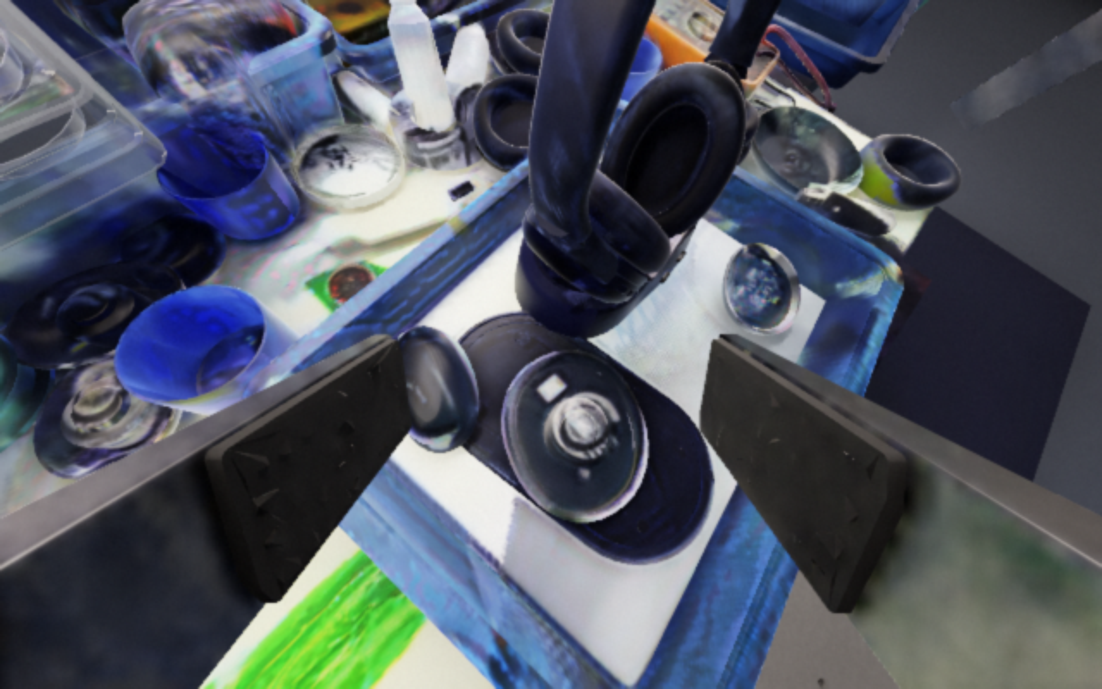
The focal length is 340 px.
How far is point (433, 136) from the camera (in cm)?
28.0
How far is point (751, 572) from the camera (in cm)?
16.2
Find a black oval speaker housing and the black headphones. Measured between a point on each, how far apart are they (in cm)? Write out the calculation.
Black oval speaker housing: pixel (577, 407), depth ≈ 19.3 cm
Black headphones: pixel (658, 198), depth ≈ 22.5 cm
Difference in the image plane ≈ 14.5 cm
Depth difference = 22.5 - 19.3 = 3.2 cm
Total distance = sqrt(difference in the image plane^2 + depth difference^2) = sqrt(14.5^2 + 3.2^2) = 14.8 cm
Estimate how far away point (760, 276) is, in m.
0.251
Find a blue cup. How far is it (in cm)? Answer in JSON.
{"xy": [267, 212], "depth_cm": 24.0}
